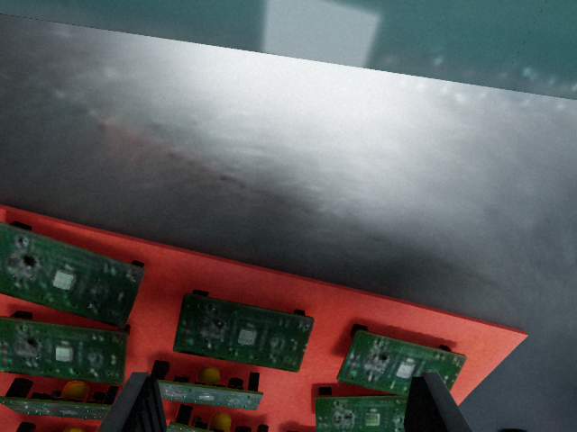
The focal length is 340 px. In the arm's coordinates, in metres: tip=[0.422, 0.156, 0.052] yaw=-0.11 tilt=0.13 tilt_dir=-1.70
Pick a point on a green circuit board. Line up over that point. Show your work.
Green circuit board: pixel (23, 250)
Where the gripper would land: (286, 269)
Gap right in the image ~ -0.099 m
Gap up in the image ~ 0.022 m
Image right, in the arm's axes = (cos(yaw), sin(yaw)) = (cos(-0.11), sin(-0.11)) = (0.994, -0.110)
Image up, in the arm's axes = (-sin(yaw), cos(yaw)) = (0.110, 0.994)
Move = gap right * image right + gap up * image up = -0.099 * (0.994, -0.110) + 0.022 * (0.110, 0.994) = (-0.096, 0.033) m
Target = tip + move = (0.422, 0.156) + (-0.096, 0.033) = (0.326, 0.189) m
Distance to move = sqrt((-0.096)**2 + 0.033**2) = 0.102 m
Lined up to begin with (within 0.02 m)? 0.102 >= 0.02, so no
